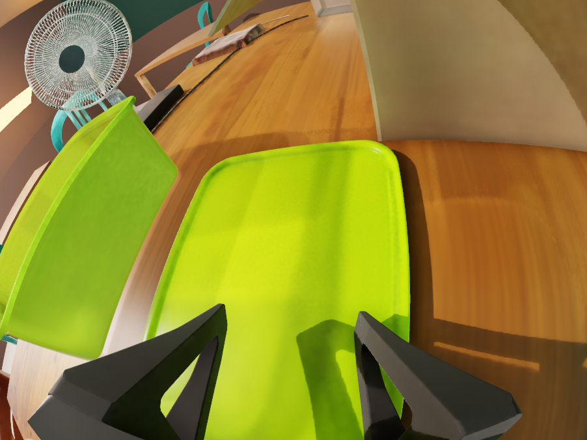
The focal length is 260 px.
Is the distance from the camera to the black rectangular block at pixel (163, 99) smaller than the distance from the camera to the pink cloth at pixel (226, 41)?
Yes
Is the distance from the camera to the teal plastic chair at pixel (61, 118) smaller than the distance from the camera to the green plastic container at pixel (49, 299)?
No
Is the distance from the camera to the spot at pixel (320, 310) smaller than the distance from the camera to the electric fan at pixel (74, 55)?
Yes
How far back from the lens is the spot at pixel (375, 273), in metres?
Somewhere near 0.127m.
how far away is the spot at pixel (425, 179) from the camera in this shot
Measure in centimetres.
Approximately 15.8cm.
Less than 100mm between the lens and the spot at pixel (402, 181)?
No
